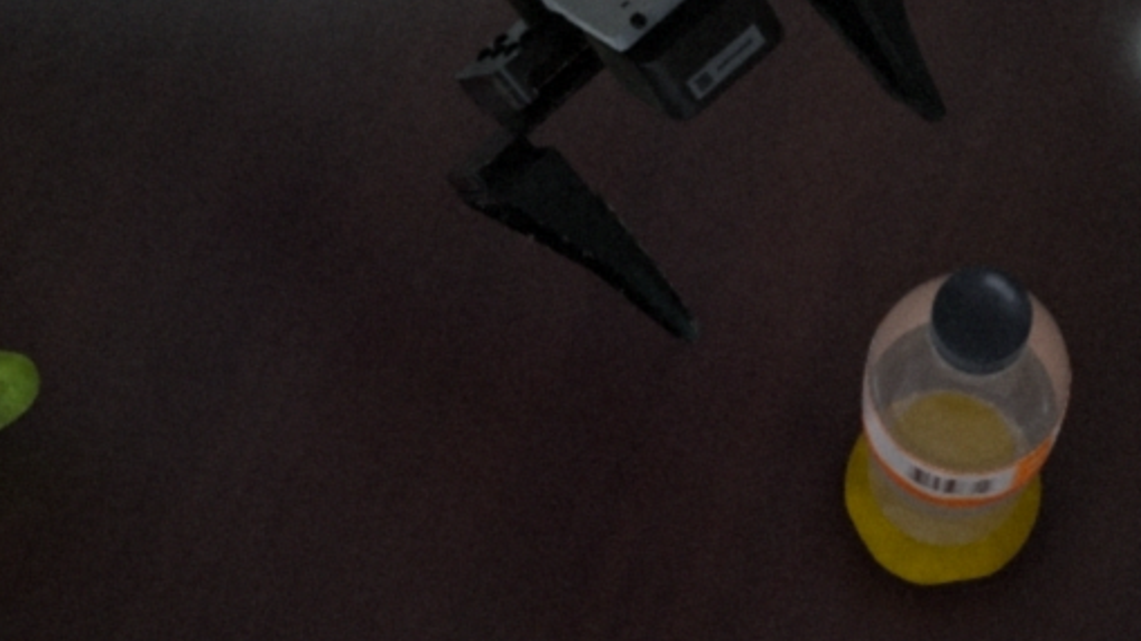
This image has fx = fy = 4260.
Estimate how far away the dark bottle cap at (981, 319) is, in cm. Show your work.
Actual size: about 3.0 cm
Edges: (981, 264), (981, 371)
Size in pixels = 371 - 264 = 107 px
Distance from the camera = focal length * actual size / size in pixels = 4260 * 3.0 / 107 = 119.4 cm
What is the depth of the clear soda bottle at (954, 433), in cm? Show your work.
Actual size: about 5.6 cm
Edges: (863, 412), (1046, 455)
Size in pixels = sqrt((1046 - 863)^2 + (455 - 412)^2) = 188 px
Distance from the camera = focal length * actual size / size in pixels = 4260 * 5.6 / 188 = 126.9 cm
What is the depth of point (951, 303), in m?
1.208
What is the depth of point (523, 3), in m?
1.241
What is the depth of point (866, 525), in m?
1.398
